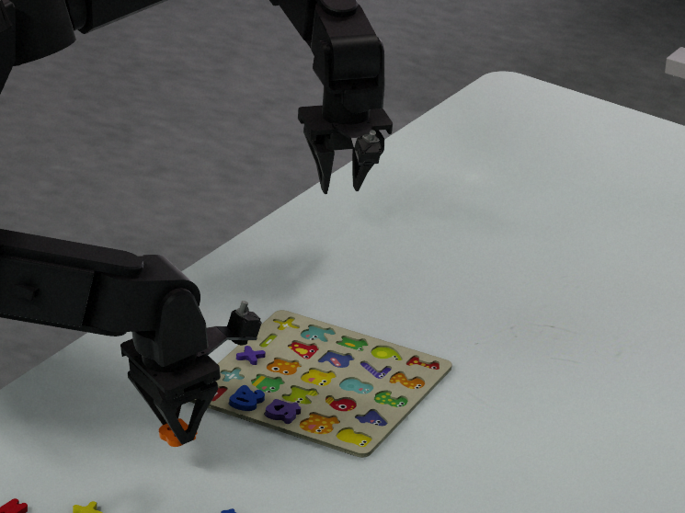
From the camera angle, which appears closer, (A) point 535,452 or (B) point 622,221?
(A) point 535,452

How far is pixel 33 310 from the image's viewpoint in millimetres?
2769

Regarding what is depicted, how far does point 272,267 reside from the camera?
3.37 meters

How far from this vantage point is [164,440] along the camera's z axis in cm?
302.3

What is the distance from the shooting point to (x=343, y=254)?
340.4 cm

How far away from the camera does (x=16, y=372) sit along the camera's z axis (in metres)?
4.63

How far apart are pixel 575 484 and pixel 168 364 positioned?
0.47 m

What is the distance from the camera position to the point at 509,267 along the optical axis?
3.40 metres

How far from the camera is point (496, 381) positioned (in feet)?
10.38

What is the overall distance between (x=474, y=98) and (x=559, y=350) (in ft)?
2.16

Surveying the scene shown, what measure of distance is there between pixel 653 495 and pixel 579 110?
0.92 meters

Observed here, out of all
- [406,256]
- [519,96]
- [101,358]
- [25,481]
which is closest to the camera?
[25,481]

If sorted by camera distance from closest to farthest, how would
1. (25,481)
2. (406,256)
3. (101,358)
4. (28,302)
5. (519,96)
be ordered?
(28,302)
(25,481)
(101,358)
(406,256)
(519,96)

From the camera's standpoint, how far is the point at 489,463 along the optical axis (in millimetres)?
3018

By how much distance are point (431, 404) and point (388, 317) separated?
0.626ft

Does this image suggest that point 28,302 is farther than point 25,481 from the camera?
No

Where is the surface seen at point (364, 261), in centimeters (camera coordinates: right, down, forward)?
(2.7, 0.6, 339.1)

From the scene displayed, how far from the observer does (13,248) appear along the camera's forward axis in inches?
108.12

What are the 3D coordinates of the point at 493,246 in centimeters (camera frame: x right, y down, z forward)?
(18.5, -1.2, 344.0)

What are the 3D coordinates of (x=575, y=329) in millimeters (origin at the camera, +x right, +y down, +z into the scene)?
(272, 85, 3276)

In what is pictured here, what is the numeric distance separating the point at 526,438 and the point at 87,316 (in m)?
0.55

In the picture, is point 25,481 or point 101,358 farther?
point 101,358

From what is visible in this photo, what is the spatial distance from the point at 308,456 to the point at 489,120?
0.87 m
